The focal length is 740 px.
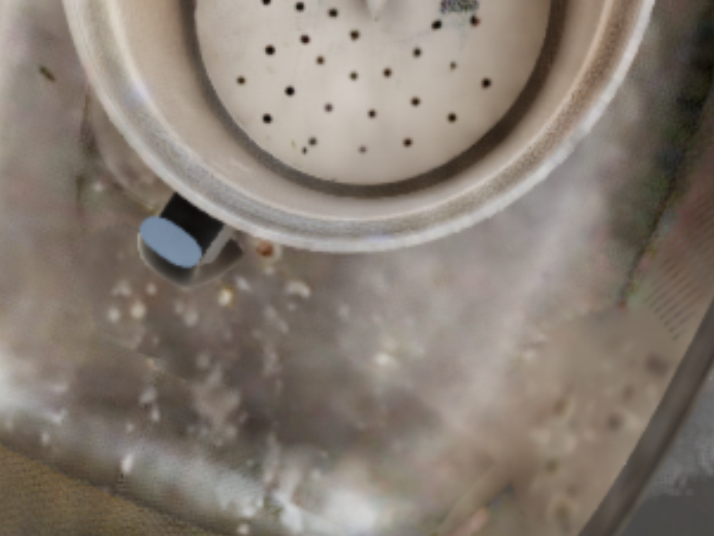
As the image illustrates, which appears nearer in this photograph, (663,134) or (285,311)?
(663,134)

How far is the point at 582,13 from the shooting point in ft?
0.740

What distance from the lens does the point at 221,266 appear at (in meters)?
0.285

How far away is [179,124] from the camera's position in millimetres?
221

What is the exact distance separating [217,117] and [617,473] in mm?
186

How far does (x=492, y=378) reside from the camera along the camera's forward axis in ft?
1.097

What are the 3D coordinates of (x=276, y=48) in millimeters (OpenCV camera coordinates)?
(-28, -74, 261)

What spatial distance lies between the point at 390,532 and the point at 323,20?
0.716 ft

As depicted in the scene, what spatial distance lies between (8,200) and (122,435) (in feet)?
0.392

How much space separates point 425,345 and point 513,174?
15.0 centimetres

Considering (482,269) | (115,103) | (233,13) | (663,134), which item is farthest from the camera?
(482,269)

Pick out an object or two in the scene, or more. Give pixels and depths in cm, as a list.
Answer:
- perforated steamer disc (307,22): 25.9 cm

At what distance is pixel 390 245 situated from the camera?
0.195m

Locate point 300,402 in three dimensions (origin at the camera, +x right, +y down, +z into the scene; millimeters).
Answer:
(-27, 63, 344)

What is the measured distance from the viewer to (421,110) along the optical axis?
26.1 centimetres

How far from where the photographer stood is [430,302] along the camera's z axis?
13.14 inches

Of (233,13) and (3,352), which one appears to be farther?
(3,352)

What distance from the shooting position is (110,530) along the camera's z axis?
0.982 feet
